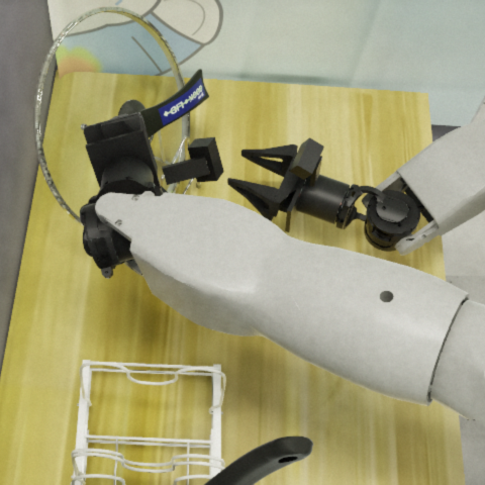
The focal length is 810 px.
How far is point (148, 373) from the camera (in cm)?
110.0
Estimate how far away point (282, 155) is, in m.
1.091
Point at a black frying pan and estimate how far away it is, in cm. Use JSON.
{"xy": [247, 475], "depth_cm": 61.7}
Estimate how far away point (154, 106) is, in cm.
106.1
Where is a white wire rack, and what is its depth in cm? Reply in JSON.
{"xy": [85, 384], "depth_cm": 105.2}
